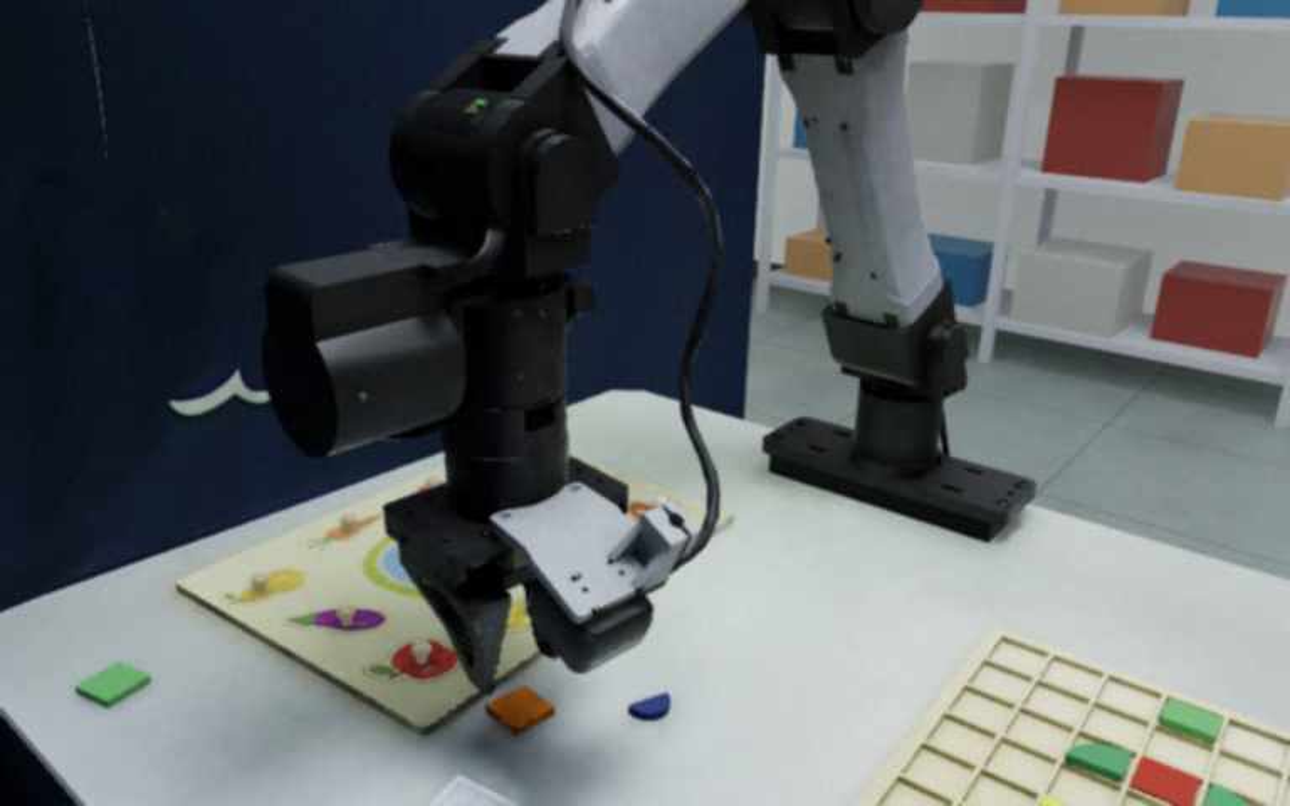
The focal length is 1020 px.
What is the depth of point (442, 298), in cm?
40.6
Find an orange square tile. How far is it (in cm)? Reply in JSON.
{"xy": [518, 706], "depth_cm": 52.6}
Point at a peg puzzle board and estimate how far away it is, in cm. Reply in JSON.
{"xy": [333, 585], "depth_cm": 63.1}
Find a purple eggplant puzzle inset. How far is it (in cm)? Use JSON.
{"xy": [325, 620], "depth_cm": 59.4}
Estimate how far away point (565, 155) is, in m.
0.394
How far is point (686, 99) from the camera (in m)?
1.006
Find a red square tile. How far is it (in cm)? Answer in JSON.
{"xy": [1144, 776], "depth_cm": 48.3}
